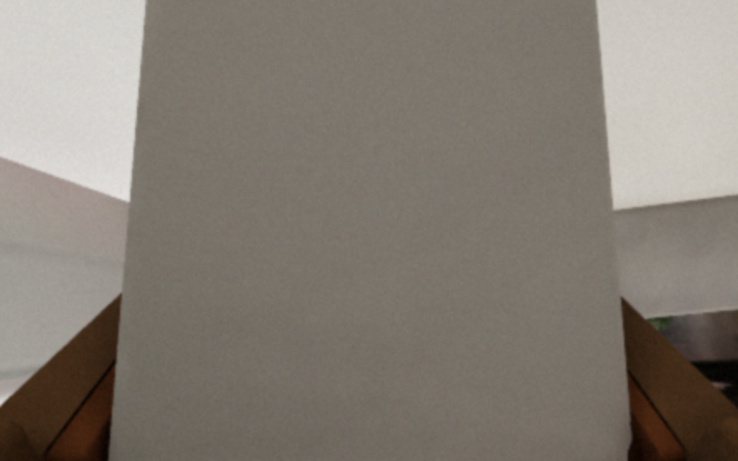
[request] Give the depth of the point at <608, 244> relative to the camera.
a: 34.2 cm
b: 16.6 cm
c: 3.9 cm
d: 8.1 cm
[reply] c
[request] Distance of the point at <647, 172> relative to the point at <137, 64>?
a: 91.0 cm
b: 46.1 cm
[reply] b
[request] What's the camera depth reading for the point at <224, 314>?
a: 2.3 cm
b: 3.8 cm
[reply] b
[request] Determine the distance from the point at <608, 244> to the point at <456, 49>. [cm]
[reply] 2.3 cm.
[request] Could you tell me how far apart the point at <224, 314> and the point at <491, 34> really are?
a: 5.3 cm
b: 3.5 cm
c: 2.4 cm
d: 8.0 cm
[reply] b
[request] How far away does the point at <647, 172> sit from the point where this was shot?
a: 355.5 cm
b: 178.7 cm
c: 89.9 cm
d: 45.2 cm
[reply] d
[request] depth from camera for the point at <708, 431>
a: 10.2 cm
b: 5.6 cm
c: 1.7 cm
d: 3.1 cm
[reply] d
